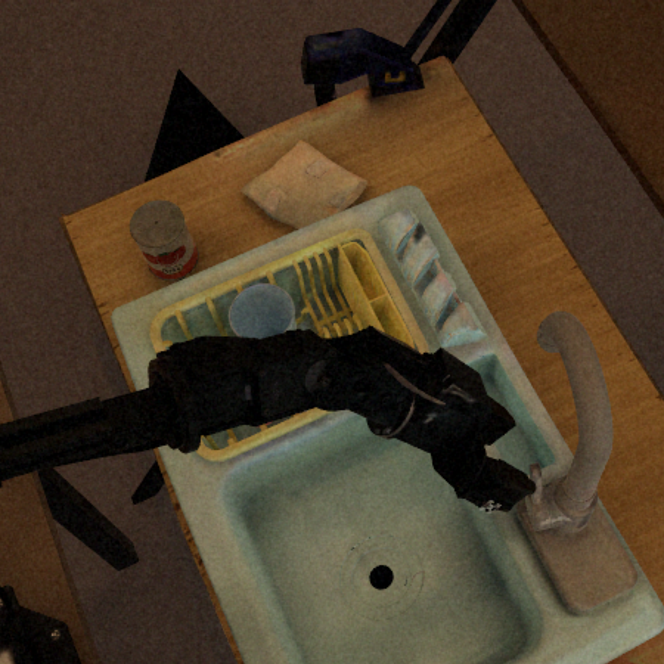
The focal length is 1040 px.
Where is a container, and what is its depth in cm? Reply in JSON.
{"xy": [174, 261], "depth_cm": 88.3}
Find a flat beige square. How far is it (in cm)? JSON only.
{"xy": [309, 176], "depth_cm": 92.4}
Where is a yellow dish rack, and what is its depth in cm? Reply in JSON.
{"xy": [362, 272], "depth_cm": 82.5}
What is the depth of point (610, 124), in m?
0.852
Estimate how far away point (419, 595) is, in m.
0.757
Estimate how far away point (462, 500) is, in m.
0.779
